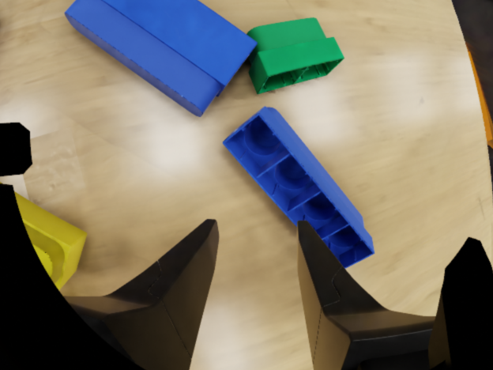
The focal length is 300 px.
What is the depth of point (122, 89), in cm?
18.0
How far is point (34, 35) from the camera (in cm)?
15.2
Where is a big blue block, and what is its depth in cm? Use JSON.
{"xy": [197, 38], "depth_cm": 17.1}
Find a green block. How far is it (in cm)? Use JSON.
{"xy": [292, 46], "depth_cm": 19.5}
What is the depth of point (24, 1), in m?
0.146
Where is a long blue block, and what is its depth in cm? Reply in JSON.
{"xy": [297, 171], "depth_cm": 22.2}
